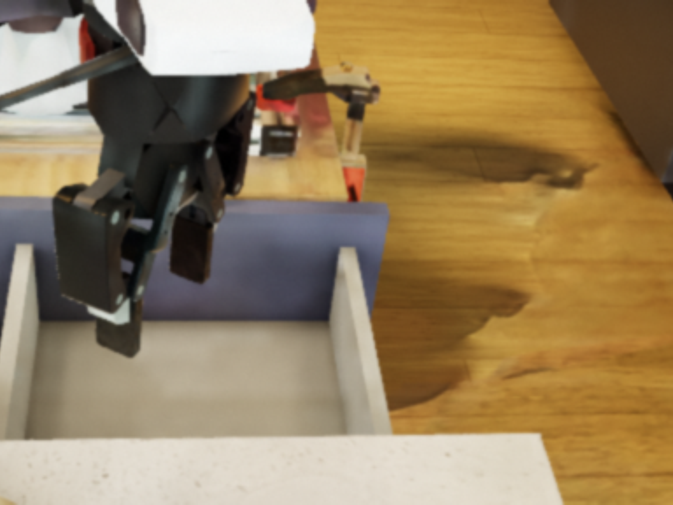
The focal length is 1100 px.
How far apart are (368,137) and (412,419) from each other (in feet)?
2.799

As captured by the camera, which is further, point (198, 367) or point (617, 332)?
point (617, 332)

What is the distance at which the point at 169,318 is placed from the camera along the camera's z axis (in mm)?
908

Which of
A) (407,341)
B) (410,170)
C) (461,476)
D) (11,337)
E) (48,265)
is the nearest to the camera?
(461,476)

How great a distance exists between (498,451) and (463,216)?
1717mm

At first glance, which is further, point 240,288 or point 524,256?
point 524,256

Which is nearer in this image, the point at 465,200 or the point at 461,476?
the point at 461,476

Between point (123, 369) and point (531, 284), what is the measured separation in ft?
4.713

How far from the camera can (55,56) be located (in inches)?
41.27

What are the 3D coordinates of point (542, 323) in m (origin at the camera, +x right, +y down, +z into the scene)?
(0.393, 0.136, 2.103)

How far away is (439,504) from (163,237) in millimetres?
223

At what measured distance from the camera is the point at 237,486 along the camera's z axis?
0.598m

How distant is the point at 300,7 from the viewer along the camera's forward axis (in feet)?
1.334

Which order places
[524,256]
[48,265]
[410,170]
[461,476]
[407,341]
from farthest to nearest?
[410,170]
[524,256]
[407,341]
[48,265]
[461,476]

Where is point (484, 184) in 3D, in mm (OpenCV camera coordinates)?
(328, -149, 2433)

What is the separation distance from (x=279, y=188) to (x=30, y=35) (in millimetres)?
278

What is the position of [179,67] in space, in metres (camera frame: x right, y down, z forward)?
(-0.056, -0.066, 0.391)

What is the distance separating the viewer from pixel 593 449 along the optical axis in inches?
73.70

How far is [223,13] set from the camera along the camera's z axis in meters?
0.393

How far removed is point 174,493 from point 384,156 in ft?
6.318

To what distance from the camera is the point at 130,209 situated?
469 mm

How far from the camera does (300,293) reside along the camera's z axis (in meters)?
0.908

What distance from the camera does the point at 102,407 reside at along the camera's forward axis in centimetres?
83.1
